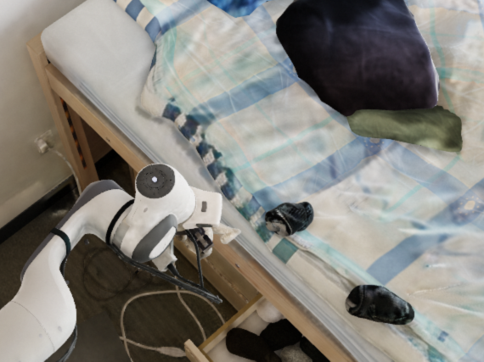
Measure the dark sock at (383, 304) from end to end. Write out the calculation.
Actual size: about 13.3 cm
Edge pixels: (348, 296), (414, 312)
Apparent size = sqrt((414 - 348)^2 + (312 - 296)^2) = 68 px
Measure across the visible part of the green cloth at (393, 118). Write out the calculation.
Actual size: about 24.5 cm
Edge pixels: (354, 112), (461, 131)
Apparent size = sqrt((461 - 354)^2 + (131 - 112)^2) = 109 px
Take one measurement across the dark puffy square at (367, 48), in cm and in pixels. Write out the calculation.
Actual size: about 32.2 cm
Edge pixels: (288, 56), (426, 43)
Apparent size = sqrt((426 - 288)^2 + (56 - 43)^2) = 139 px
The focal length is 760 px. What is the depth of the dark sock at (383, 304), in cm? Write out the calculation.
Depth = focal length * actual size / apparent size = 760 * 13.3 / 68 = 148.6 cm
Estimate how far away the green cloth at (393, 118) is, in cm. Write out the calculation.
Depth = focal length * actual size / apparent size = 760 * 24.5 / 109 = 170.8 cm
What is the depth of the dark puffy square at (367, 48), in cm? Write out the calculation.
Depth = focal length * actual size / apparent size = 760 * 32.2 / 139 = 176.1 cm
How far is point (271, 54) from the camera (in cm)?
191.1
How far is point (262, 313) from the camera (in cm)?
210.5
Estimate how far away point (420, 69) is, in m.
1.744
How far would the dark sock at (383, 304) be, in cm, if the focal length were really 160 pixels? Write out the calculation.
Depth = focal length * actual size / apparent size = 160 * 13.3 / 68 = 31.3 cm
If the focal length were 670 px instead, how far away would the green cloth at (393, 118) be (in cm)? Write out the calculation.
Depth = focal length * actual size / apparent size = 670 * 24.5 / 109 = 150.6 cm
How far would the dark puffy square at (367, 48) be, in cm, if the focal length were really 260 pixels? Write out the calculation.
Depth = focal length * actual size / apparent size = 260 * 32.2 / 139 = 60.2 cm
